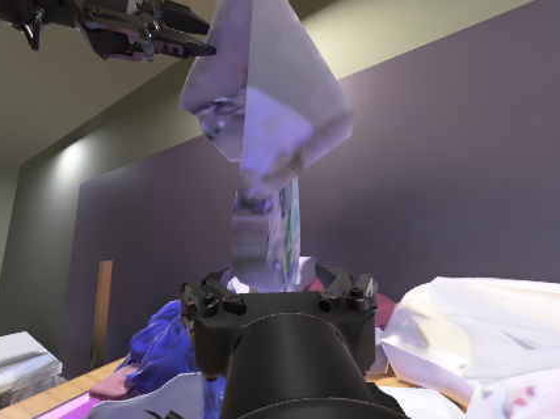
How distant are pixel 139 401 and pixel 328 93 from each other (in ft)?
1.509

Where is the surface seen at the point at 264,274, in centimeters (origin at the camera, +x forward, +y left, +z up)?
(17.2, 1.5, -5.2)

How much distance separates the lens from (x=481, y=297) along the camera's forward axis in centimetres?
43.3

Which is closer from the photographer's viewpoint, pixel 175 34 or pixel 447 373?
pixel 175 34

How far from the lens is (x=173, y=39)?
21.3cm

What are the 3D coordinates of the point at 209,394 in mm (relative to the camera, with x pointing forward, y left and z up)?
(336, 118, -299)

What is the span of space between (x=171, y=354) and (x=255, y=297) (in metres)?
0.377

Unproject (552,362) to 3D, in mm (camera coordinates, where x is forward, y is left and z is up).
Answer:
(357, -386, -220)

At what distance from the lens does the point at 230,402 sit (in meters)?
0.057

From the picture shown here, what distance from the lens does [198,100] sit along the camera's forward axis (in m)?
0.316

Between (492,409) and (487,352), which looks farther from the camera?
(487,352)

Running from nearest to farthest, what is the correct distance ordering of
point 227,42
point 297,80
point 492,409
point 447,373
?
point 297,80
point 227,42
point 492,409
point 447,373

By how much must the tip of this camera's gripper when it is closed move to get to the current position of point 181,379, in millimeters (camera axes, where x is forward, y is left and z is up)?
(110, 154, -217)

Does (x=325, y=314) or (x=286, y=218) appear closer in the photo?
(x=325, y=314)

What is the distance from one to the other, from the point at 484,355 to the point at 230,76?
56.1 cm

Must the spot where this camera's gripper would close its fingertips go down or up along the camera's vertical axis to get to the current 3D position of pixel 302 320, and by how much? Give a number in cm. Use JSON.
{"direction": "up", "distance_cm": 2.0}

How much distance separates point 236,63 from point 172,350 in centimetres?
48.7

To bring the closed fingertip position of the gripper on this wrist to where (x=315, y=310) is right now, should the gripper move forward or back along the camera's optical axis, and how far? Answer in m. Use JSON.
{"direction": "back", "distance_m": 0.114}

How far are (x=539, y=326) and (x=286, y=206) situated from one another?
0.495 m

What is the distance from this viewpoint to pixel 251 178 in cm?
12.5

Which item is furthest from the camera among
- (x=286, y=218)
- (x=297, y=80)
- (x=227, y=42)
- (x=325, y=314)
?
(x=227, y=42)

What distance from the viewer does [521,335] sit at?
0.387 metres

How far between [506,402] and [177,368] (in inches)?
18.05

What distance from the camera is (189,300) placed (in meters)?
0.130

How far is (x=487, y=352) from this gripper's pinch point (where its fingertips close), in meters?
0.390

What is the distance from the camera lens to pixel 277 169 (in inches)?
4.83

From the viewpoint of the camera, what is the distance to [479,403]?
301mm
